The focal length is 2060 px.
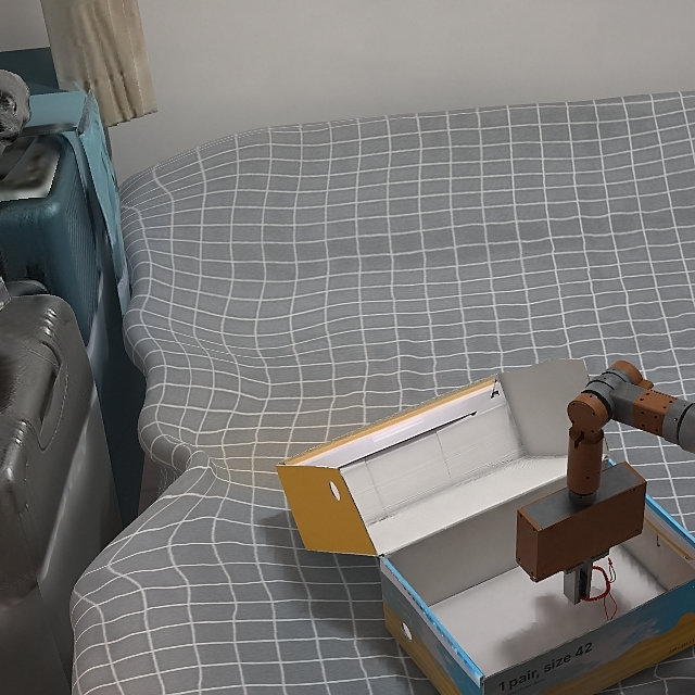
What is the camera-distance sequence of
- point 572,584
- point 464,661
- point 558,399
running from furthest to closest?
point 558,399, point 572,584, point 464,661

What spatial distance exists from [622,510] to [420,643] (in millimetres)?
290

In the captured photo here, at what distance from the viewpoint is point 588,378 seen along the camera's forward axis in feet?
8.585

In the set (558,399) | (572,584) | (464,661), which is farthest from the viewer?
(558,399)

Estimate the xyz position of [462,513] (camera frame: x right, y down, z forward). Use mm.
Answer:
(144, 208, 2579)

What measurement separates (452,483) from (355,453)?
0.147 meters

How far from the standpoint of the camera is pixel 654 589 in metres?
2.595

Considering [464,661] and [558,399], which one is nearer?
[464,661]

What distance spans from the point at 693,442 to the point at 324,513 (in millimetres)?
531

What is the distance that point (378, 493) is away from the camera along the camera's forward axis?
274.5 centimetres

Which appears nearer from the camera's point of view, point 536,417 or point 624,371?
point 624,371

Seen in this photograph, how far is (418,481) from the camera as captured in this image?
9.080 ft

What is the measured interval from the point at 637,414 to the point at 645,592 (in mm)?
351

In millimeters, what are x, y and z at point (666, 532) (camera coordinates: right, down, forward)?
(393, 228, 2540)

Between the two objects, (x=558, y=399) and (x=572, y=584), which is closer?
(x=572, y=584)

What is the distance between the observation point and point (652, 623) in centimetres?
245.0

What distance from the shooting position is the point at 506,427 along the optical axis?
9.273 ft

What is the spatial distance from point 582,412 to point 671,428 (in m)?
0.107

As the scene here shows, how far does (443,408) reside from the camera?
9.151ft

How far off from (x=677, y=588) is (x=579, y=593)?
5.45 inches

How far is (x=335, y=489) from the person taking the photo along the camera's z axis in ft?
8.935

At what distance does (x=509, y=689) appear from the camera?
2.371m

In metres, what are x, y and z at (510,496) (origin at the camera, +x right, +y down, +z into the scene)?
(0.204, 0.187, 2.572)
